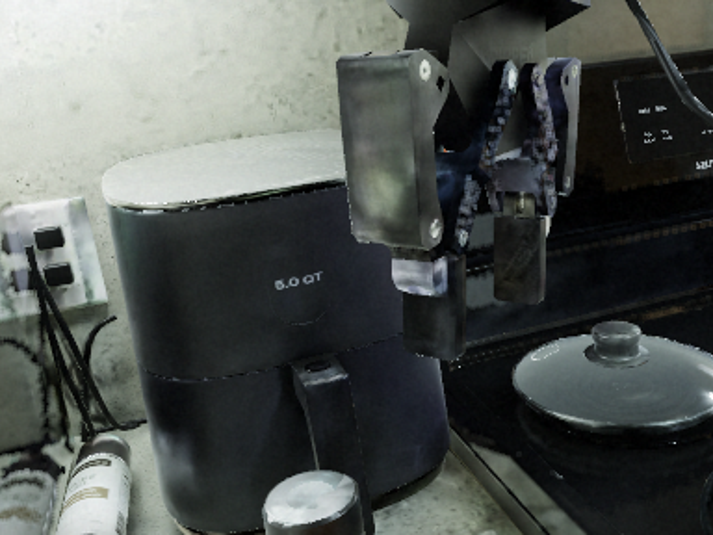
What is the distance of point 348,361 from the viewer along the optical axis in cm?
56.4

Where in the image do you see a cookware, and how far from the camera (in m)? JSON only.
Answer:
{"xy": [556, 383], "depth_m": 0.610}

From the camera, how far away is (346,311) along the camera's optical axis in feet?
1.821

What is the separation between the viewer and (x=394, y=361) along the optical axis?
0.581 meters

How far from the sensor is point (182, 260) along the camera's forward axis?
20.53 inches

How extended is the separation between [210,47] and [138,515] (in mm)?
466

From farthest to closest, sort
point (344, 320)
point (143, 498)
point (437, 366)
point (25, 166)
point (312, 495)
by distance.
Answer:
point (25, 166) → point (143, 498) → point (437, 366) → point (344, 320) → point (312, 495)

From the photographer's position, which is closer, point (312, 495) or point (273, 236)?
point (312, 495)

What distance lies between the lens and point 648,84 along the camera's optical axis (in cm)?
77.4

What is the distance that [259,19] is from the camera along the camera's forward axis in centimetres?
76.4

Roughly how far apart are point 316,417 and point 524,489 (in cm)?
17.5

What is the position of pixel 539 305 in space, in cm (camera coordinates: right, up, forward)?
(20.3, -4.2, 78.0)

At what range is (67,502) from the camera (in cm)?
60.5

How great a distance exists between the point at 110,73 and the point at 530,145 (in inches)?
22.58

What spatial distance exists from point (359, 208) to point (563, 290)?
60.8 centimetres

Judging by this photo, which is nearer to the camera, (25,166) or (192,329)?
(192,329)

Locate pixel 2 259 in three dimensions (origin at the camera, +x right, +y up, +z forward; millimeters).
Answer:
(-292, 7, 612)

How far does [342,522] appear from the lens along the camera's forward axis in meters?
0.256
